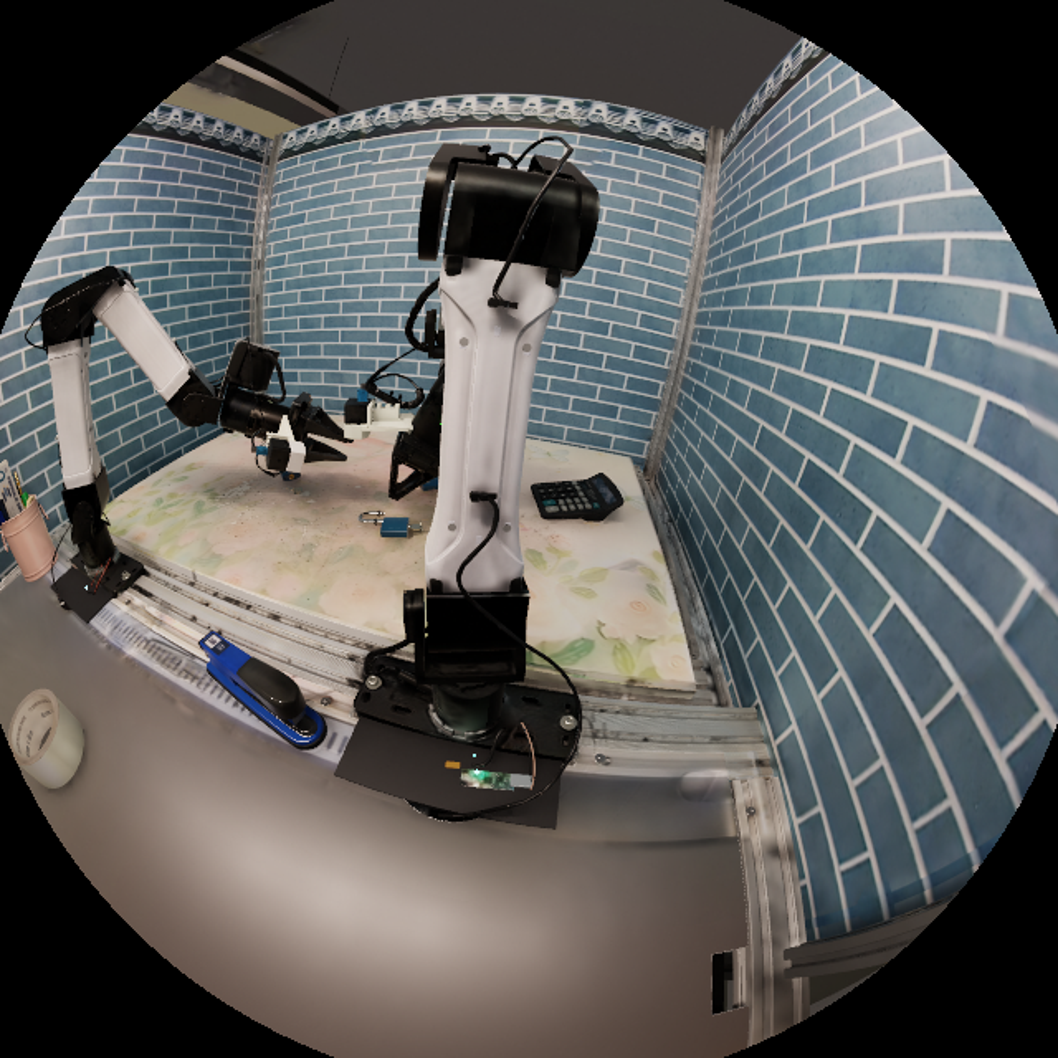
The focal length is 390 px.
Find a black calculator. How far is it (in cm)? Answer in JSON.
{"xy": [556, 498], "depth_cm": 67.2}
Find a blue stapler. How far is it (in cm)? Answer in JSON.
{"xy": [285, 705], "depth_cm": 22.9}
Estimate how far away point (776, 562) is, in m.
0.380
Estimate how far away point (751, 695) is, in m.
0.375
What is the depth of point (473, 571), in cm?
23.6
